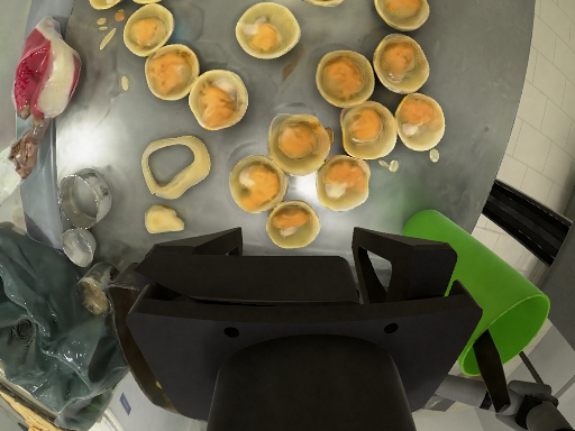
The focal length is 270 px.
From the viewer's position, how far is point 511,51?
19.5cm

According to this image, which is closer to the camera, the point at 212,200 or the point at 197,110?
the point at 197,110

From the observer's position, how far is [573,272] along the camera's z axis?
224mm

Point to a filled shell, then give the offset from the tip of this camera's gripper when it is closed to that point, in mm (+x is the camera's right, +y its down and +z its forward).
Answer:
(350, 182), offset (52, -44, 79)

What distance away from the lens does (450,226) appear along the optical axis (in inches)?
8.96

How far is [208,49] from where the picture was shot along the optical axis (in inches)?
8.35

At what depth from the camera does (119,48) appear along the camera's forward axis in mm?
205

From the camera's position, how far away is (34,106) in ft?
0.549

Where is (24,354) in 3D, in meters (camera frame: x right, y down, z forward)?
(-0.411, 0.217, 0.244)

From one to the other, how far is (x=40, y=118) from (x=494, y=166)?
1.610 ft

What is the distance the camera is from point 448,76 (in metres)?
0.216

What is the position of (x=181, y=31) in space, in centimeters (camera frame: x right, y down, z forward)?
(-10.0, -17.2, 20.3)

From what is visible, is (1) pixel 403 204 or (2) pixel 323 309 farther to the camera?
(1) pixel 403 204

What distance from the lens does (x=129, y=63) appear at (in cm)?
21.2

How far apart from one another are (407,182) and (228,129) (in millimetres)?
186

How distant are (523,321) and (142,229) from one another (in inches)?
15.45

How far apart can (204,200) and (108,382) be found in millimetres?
345
